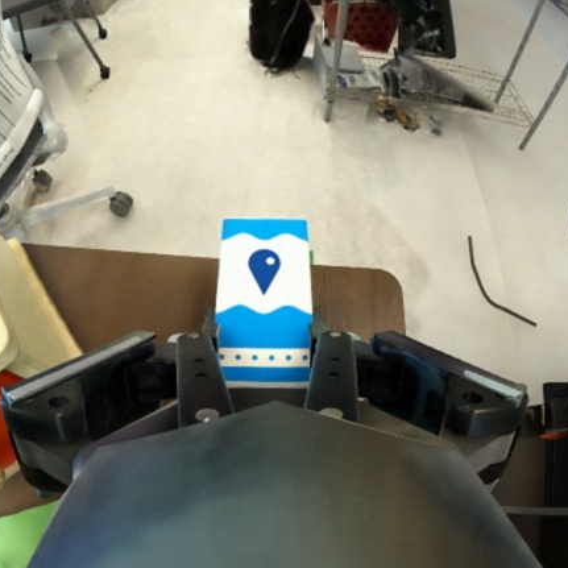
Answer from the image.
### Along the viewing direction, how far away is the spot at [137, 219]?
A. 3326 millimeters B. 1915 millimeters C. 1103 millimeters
C

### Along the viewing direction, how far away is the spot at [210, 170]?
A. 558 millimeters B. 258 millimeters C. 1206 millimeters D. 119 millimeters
C

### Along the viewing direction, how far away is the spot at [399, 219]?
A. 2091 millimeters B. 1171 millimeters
B

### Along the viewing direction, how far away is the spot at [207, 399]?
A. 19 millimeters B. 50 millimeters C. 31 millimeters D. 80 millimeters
D

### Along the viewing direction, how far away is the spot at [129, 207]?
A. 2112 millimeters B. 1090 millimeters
B

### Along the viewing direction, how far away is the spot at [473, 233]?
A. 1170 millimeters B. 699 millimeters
A

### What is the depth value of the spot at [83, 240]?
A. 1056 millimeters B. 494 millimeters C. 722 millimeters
A

